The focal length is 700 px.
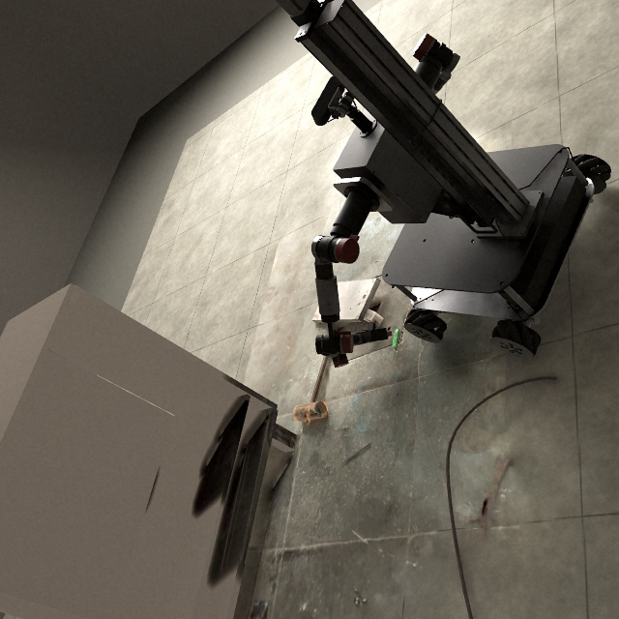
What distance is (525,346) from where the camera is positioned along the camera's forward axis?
84.84 inches

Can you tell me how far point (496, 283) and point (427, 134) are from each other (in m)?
0.500

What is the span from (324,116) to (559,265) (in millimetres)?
869

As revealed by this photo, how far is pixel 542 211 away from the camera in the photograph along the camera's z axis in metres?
2.115

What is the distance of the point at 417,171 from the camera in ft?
7.033

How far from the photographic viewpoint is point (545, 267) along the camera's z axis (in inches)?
85.72

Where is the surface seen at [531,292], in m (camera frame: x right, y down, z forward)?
(0.686, -0.052, 2.149)

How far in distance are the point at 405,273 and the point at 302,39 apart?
949 mm

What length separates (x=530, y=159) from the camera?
227.2 cm

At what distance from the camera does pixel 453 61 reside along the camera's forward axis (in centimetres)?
223.3

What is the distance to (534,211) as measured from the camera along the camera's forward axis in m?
2.120

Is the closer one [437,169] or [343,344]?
[437,169]

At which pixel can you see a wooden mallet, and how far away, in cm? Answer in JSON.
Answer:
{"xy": [315, 409], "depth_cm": 280.0}

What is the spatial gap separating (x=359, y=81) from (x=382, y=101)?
91 mm

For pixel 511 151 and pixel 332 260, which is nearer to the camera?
pixel 332 260

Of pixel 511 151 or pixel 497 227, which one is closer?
pixel 497 227

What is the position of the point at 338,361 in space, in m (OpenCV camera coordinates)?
(0.104, 0.183, 2.458)

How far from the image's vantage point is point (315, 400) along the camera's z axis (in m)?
2.887
